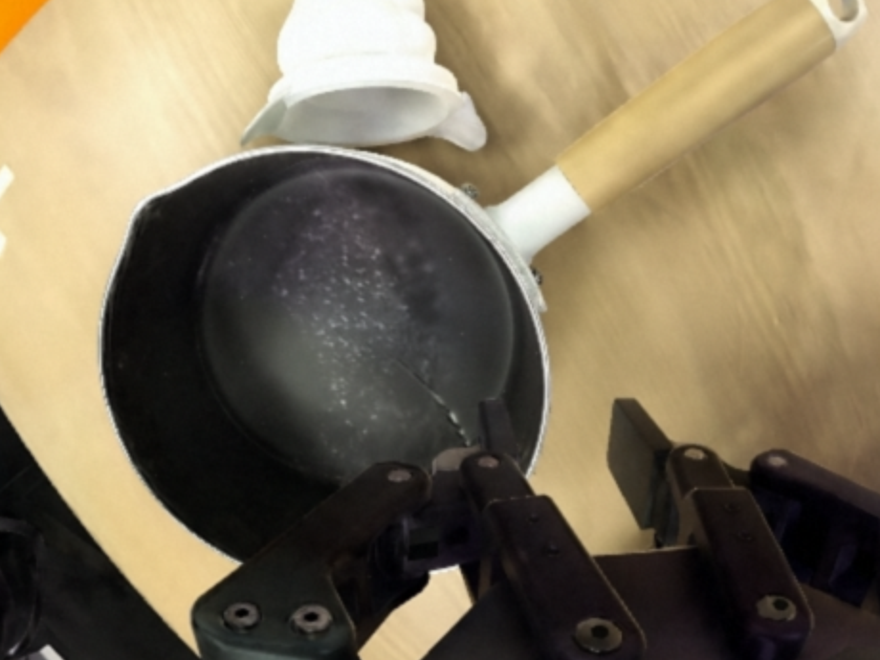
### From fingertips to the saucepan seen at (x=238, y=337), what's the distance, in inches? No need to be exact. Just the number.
7

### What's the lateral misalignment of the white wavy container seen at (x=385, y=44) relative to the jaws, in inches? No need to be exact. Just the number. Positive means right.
-2

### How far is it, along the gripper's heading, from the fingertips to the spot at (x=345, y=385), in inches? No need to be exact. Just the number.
4

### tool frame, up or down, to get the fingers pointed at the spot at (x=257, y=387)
down

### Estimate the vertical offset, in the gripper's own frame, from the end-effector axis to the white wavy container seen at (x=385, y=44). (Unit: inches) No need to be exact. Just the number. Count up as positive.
+5

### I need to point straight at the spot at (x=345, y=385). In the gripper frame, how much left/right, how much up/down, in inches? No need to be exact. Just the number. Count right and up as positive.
(-3, -1)

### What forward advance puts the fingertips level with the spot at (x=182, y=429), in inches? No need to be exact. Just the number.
3

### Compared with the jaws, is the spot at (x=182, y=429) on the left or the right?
left

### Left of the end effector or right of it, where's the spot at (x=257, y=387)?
left

